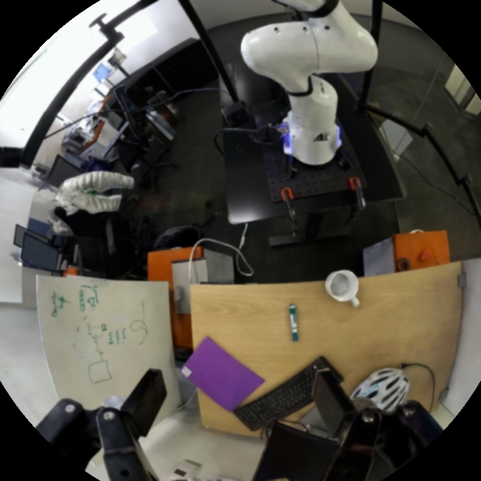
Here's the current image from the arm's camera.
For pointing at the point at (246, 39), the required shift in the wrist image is up.
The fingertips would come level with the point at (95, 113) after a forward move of 136mm.
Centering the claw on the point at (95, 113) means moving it 276mm to the left and 324mm up.
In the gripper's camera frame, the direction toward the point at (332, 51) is up.
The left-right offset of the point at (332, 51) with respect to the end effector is 147mm to the right.
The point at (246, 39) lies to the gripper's right.
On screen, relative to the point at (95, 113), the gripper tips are lower.
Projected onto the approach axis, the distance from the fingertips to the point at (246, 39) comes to 96mm.
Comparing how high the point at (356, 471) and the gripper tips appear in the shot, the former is lower.
